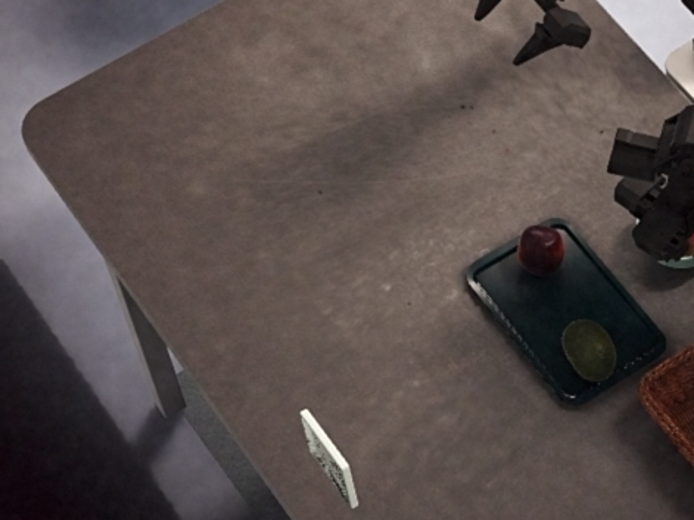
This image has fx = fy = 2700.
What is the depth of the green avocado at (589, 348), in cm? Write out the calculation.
Actual span: about 8.3 cm
Endpoints: (575, 321), (604, 378)
Apparent span = sqrt((604 - 575)^2 + (378 - 321)^2) = 64 px
Depth = focal length * actual span / apparent span = 2700 * 8.3 / 64 = 350.2 cm
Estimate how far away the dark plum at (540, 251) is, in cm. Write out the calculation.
Actual span: about 6.6 cm
Endpoints: (540, 225), (540, 275)
Apparent span = 275 - 225 = 50 px
Depth = focal length * actual span / apparent span = 2700 * 6.6 / 50 = 356.4 cm
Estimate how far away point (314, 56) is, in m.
3.864
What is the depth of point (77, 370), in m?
4.506
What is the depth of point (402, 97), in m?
3.809
